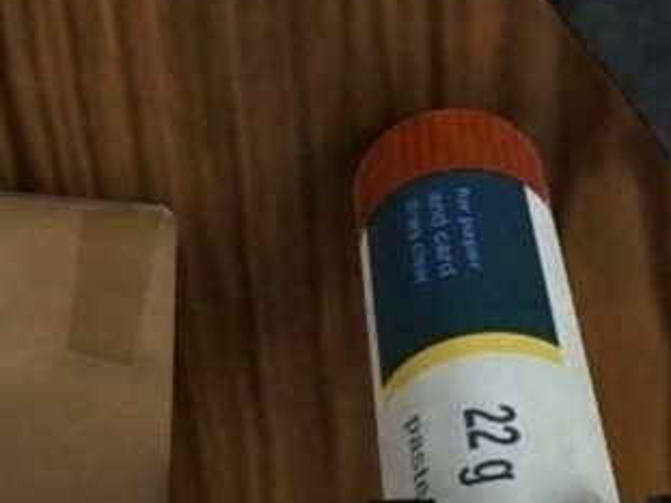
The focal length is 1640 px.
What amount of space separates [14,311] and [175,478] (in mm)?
73

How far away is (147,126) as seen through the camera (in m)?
0.243

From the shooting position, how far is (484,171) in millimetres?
219

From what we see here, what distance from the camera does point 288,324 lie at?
0.883 ft

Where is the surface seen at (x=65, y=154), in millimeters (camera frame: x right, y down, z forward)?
(-41, -15, 245)

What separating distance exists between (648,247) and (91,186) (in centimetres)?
8.8

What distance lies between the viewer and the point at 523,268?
0.206m

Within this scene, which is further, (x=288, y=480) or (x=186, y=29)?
(x=288, y=480)

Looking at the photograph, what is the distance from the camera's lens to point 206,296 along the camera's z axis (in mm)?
264

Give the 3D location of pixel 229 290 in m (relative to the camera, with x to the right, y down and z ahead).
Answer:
(-0.017, 0.006, 0.264)

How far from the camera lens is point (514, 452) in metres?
0.182

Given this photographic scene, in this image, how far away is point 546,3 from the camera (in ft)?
0.763

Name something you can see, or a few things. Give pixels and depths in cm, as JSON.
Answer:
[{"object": "orange capped glue", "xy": [518, 450], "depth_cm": 18.2}]

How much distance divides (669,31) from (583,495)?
573mm

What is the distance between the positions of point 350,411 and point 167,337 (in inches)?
2.37

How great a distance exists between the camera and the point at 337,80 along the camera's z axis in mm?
239
